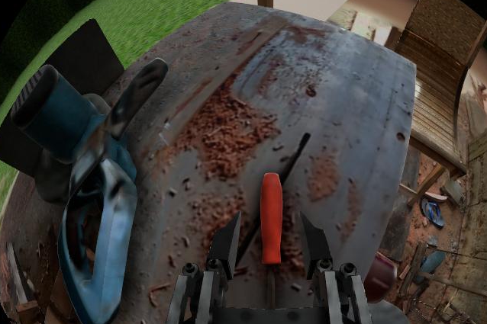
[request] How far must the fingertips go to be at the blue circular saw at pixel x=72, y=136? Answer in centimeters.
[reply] Approximately 25.2cm
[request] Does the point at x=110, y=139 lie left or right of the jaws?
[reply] Left
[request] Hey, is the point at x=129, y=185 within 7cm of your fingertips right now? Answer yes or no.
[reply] No
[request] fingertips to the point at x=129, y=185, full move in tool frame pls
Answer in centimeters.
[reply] Left 13.7cm; up 1.5cm; forward 1.2cm
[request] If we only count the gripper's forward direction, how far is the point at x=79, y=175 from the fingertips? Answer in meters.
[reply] Approximately 0.010m
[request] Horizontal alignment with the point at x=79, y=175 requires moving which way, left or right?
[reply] Left
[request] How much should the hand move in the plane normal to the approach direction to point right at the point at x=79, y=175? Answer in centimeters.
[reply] Left 21.3cm; up 2.7cm
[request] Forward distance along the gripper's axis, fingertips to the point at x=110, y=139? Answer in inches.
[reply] Approximately 1.9in
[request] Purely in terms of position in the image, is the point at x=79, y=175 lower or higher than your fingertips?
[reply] Higher
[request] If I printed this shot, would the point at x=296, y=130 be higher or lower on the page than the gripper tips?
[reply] Higher
